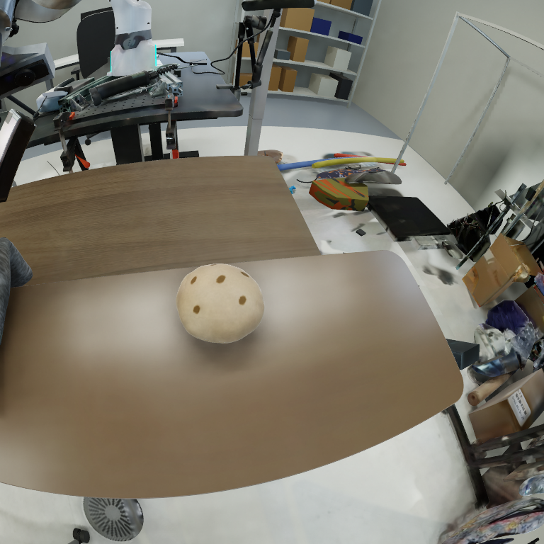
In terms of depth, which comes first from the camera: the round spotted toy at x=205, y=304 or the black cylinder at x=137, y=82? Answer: The round spotted toy.
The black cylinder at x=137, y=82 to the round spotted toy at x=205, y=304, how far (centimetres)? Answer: 72.7 centimeters.
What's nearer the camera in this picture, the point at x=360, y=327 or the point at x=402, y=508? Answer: The point at x=360, y=327.
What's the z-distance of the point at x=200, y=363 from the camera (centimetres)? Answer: 15.1 centimeters.
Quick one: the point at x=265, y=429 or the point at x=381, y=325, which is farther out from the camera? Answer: The point at x=381, y=325.
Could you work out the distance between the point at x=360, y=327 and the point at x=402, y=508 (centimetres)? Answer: 107.4 centimeters.
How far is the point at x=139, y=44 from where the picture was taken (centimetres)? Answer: 52.9 centimeters.
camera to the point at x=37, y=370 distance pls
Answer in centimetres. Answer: 12.2 centimeters.
